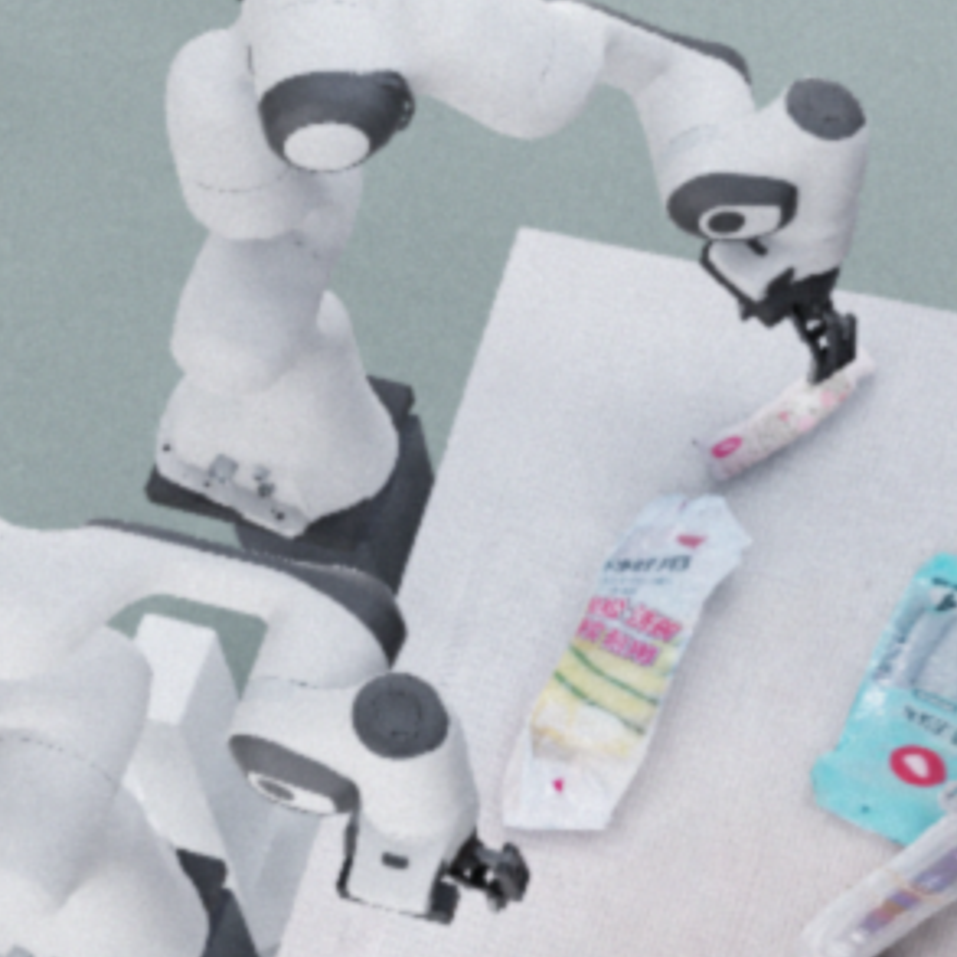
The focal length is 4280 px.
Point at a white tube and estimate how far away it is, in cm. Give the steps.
Position in the image: (743, 442)
Opposite edges: (707, 463), (855, 373)
Size in the image = √((855 - 707)² + (463 - 373)²) = 173 px
Physical size ≈ 16.2 cm
Distance from the camera = focal length · physical size / size in the image = 4280 · 16.2 / 173 = 400.8 cm
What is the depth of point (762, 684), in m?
3.847
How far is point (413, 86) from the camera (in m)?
3.380
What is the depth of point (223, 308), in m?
3.593
